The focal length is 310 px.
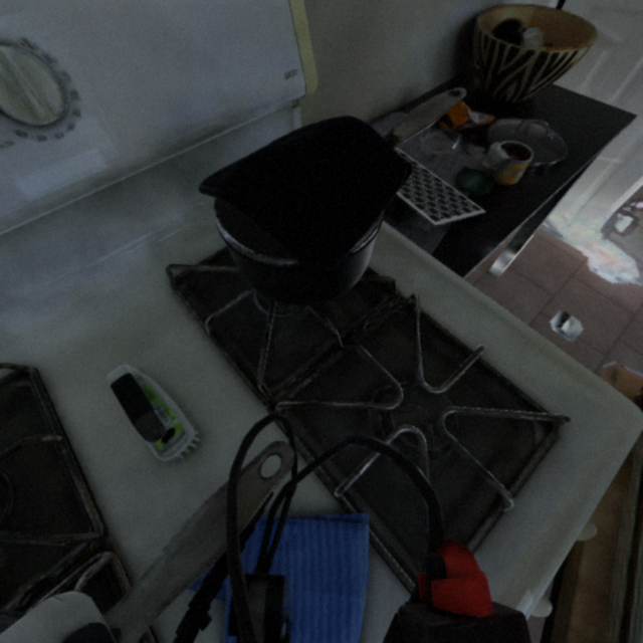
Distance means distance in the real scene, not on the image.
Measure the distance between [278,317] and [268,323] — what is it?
62 millimetres

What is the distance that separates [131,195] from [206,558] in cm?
39.3

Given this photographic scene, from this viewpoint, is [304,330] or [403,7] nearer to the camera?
[304,330]

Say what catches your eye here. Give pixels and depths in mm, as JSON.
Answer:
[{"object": "grey frying pan", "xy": [185, 556], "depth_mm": 180}, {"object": "patterned bowl", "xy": [503, 67], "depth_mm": 811}, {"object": "black saucepan", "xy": [294, 282], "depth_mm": 291}, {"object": "black cloth mitt", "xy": [339, 187], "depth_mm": 277}, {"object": "burner grate", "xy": [189, 268], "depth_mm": 380}]

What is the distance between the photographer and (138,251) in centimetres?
42.5

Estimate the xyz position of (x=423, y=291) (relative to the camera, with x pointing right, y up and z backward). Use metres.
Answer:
(0.134, 0.039, -0.404)

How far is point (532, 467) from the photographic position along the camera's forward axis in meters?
0.29

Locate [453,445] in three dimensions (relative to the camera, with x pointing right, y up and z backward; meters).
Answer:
(0.119, -0.112, -0.278)

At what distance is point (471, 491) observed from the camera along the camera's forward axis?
1.008 ft

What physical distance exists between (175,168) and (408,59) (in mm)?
793

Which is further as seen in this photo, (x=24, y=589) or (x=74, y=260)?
(x=74, y=260)

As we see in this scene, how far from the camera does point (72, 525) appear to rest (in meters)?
0.30

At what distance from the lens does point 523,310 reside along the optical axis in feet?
4.72

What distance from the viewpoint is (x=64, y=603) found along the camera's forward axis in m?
0.09

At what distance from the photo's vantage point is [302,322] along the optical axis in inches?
15.91

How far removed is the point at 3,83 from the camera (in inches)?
9.29

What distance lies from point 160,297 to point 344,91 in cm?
69.5

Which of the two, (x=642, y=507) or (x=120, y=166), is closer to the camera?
(x=120, y=166)
